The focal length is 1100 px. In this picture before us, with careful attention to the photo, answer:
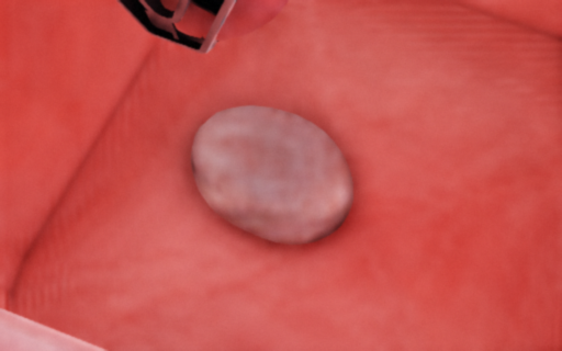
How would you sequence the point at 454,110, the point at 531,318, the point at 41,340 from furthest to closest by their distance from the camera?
the point at 454,110
the point at 531,318
the point at 41,340

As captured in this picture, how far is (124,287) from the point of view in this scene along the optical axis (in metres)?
0.288

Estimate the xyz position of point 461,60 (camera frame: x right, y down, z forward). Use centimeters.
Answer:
(5.1, -3.3, 31.4)

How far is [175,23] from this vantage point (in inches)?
8.25

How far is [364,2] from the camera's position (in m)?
0.324

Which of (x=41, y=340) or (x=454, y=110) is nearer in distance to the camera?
(x=41, y=340)

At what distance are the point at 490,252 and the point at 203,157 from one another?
0.080 metres

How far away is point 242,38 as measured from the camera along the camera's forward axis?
32.2 centimetres

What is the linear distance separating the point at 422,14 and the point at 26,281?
0.441ft

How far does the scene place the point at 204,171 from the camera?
0.964 feet

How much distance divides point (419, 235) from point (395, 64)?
0.052 m

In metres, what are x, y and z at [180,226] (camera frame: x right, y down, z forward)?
(-0.027, 0.014, 0.296)

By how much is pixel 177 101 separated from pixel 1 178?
63 millimetres

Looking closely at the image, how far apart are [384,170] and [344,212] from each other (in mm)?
18

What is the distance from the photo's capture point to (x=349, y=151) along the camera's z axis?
30.8 centimetres

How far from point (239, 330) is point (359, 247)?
0.132 ft

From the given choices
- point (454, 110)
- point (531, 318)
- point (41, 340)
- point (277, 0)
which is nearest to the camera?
point (41, 340)

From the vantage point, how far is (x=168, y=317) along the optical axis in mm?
284

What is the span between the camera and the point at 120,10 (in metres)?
0.294

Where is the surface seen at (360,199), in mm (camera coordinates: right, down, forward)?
(22, 6, 302)

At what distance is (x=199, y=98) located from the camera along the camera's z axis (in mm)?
313

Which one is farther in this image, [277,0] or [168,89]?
[168,89]
